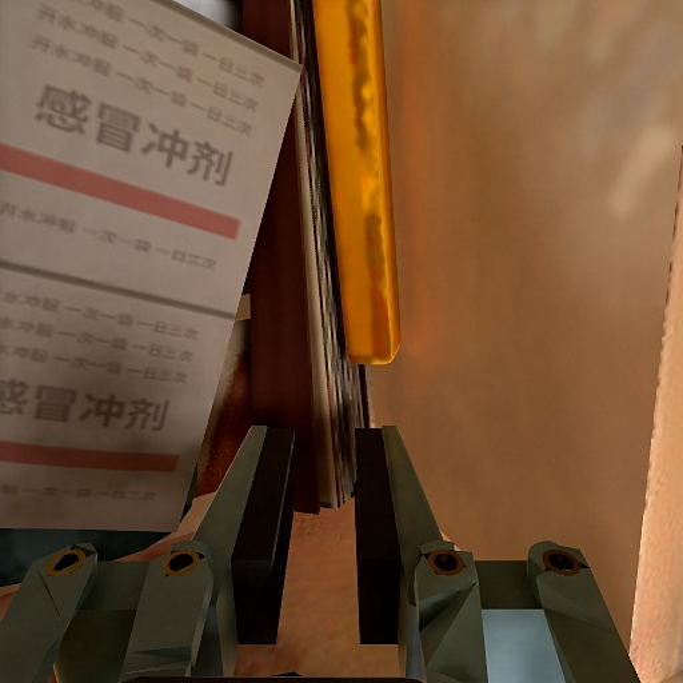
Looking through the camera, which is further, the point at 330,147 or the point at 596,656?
the point at 330,147

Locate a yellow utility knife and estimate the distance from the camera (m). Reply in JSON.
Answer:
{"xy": [347, 138], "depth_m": 0.131}

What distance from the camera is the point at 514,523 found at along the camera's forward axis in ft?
0.427

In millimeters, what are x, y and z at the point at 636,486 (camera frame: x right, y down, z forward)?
(55, 27, 94)

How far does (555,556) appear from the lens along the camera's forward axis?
0.087 metres

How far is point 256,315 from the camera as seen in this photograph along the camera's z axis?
0.150 m

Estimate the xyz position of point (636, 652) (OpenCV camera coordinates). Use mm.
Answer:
(62, 65, 105)

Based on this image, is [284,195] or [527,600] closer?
[527,600]

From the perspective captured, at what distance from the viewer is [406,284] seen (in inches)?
6.15

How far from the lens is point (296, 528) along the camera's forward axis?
0.175 metres

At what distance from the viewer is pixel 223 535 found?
98 mm

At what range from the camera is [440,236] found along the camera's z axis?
135mm

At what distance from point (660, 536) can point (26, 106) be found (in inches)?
6.15

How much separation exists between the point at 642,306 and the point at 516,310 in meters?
0.030

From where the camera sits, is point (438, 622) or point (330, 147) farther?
point (330, 147)

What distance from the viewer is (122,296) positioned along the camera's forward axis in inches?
4.89

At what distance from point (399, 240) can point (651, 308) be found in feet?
0.270
